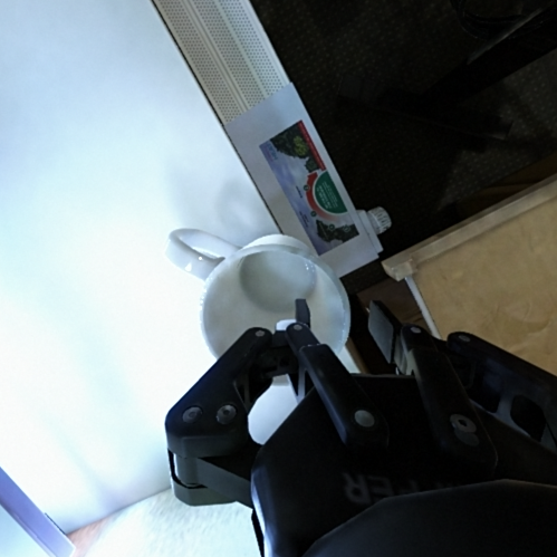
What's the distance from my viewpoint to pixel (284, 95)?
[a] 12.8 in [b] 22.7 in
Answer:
a
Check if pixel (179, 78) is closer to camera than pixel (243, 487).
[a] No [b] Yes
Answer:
a
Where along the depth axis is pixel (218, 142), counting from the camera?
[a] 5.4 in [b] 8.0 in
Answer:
b
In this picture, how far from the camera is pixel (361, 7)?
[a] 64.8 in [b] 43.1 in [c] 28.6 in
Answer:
c
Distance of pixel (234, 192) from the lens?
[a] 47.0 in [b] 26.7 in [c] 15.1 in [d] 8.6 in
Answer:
d
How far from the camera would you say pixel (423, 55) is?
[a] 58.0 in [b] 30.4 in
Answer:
b
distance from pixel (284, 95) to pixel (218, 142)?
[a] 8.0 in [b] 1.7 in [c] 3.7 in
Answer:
a
